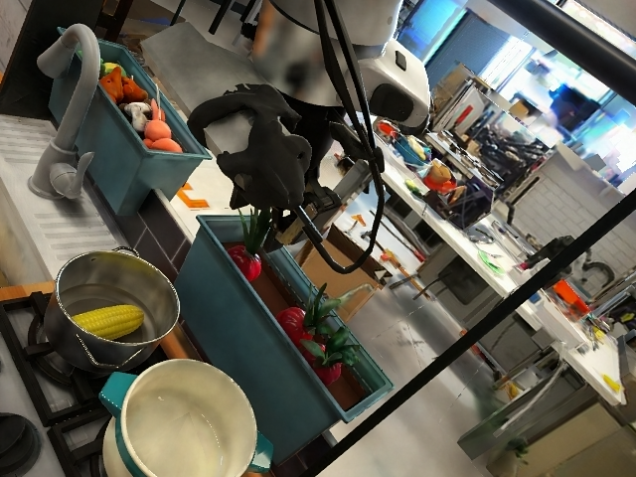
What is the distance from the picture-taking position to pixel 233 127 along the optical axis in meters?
0.272

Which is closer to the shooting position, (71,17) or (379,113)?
(379,113)

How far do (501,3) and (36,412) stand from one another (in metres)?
0.504

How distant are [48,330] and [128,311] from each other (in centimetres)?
7.5

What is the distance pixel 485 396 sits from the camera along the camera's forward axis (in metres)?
2.128

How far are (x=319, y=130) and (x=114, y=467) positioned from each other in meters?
0.313

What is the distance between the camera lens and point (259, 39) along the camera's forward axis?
0.304m

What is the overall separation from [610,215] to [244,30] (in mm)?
261

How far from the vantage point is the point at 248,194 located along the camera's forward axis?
0.265 metres

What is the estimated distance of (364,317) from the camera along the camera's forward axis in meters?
2.007

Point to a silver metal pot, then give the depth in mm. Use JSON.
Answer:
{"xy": [151, 290], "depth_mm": 521}

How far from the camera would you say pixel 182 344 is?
583mm

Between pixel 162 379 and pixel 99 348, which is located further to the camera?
pixel 162 379

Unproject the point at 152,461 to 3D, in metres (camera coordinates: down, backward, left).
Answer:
(0.200, -0.416, 0.148)

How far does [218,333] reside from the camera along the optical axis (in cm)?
50.9

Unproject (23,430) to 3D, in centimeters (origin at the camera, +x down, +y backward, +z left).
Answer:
(15.7, -37.9, 24.1)

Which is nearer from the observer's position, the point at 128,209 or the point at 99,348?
the point at 99,348

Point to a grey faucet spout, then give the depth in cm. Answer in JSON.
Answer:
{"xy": [52, 58], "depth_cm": 59.8}

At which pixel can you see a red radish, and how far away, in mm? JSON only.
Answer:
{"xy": [333, 349], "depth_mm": 429}

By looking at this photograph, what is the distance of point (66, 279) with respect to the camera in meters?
0.469
